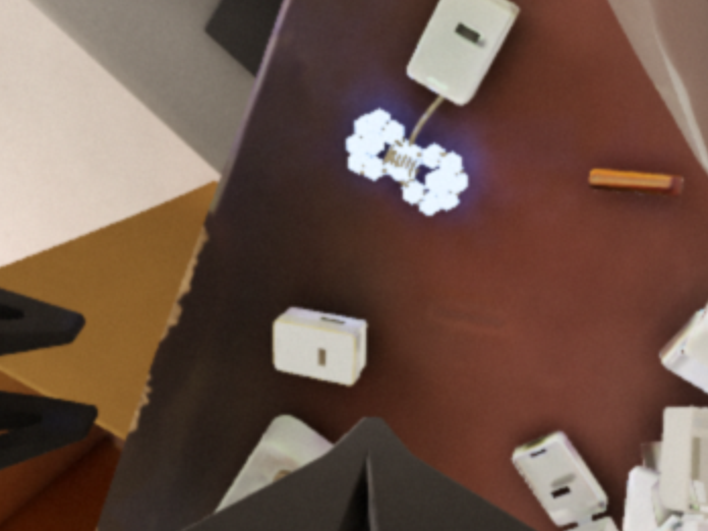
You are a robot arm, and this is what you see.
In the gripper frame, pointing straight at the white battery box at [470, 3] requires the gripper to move up.
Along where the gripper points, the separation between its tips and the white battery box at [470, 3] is 0.06 m.
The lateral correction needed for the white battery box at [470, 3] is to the right.
